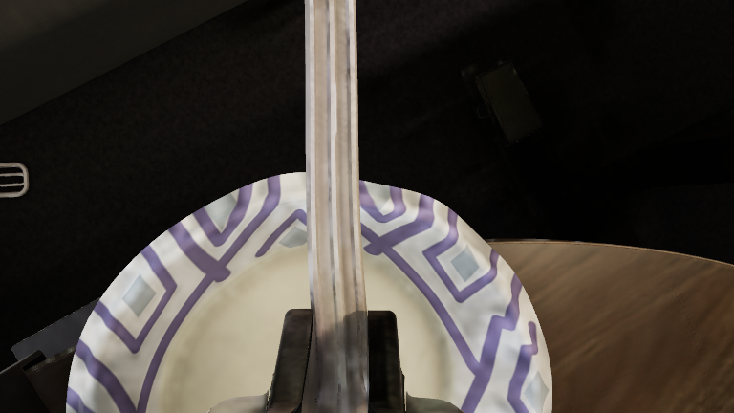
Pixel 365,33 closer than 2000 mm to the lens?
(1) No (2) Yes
(2)
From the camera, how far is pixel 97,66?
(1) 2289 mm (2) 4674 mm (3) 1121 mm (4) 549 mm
(3)
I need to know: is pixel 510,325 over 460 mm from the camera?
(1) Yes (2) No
(2)
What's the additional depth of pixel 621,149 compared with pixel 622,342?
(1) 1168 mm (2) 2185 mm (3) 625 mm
(1)
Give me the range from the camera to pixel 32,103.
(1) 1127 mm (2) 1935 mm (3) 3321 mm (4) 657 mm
(1)
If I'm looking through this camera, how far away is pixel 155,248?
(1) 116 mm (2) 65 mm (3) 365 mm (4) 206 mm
(4)
